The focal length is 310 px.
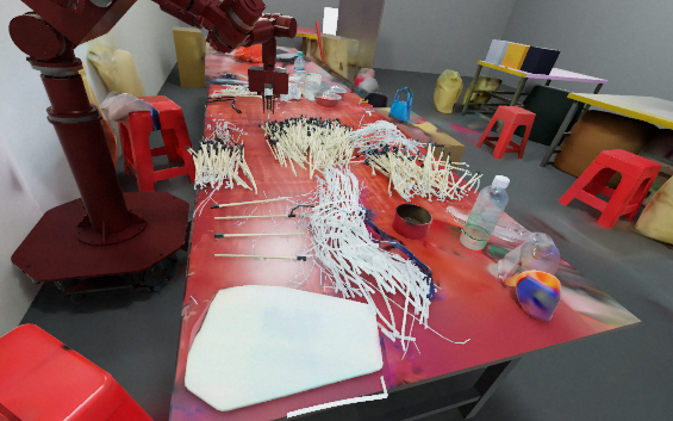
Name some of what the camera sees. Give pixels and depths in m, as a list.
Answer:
- red round tin (409, 227): 0.793 m
- white sheet (260, 365): 0.475 m
- clear water bottle (479, 214): 0.751 m
- red plastic stool (135, 138): 1.773 m

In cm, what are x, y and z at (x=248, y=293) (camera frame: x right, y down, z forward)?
(-16.7, 15.8, 58.5)

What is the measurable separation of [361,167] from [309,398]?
822 mm

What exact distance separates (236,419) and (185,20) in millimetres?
1391

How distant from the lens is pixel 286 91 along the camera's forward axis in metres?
1.141

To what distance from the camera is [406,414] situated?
0.908 metres

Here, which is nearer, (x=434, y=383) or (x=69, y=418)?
(x=69, y=418)

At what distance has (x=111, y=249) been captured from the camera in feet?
3.911

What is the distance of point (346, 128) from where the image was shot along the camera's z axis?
4.106 ft

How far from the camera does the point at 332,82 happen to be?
2247 millimetres

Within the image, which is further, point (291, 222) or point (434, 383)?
point (434, 383)

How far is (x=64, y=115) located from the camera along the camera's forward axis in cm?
97.9

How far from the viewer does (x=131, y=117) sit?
172.0 cm

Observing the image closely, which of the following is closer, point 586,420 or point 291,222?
point 291,222

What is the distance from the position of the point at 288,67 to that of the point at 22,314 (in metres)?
2.210

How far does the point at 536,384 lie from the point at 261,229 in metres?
1.246

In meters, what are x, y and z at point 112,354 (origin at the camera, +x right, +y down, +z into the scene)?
(-0.799, 0.515, 1.100)

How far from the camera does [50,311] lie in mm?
1207
